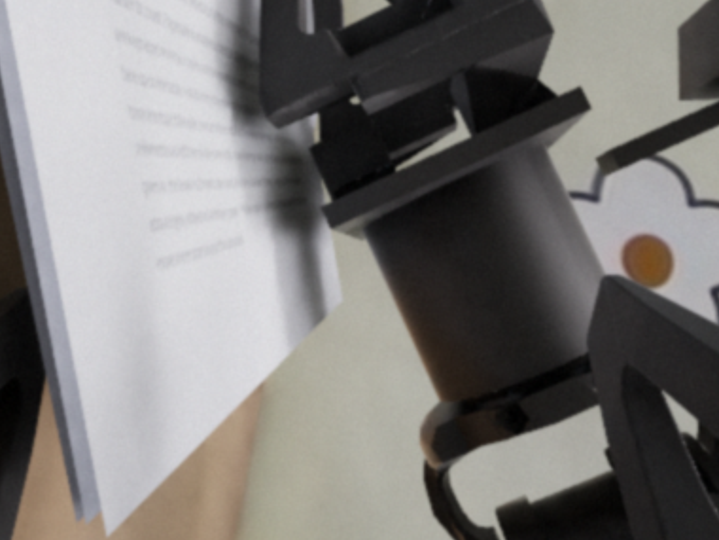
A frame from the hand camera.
**Question:** What depth does the camera see the point at (286, 270) at, in centimetres? Answer in JSON.
**Answer:** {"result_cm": 23.3}

**Question:** I'd like to know how much farther the point at (349, 324) is than the point at (657, 143) from where the camera is. I need it in centimetres. Answer in JSON.
**Answer:** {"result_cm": 16.1}

**Question:** Give the depth of the point at (133, 539) relative to the camera. I need it in centimetres. Answer in JSON.
**Answer:** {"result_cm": 24.1}

**Question:** Tell me which of the point at (309, 65) and the point at (606, 222) sits nearer to the lens. Answer in JSON.
**Answer:** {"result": "point at (309, 65)"}

**Question:** distance camera the point at (668, 287)
I need it in centimetres. Answer in JSON.
**Answer:** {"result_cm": 37.5}

**Question:** Distance of the point at (657, 143) relative to the point at (668, 287), in centimetres? Answer in JSON.
**Answer:** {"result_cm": 15.4}

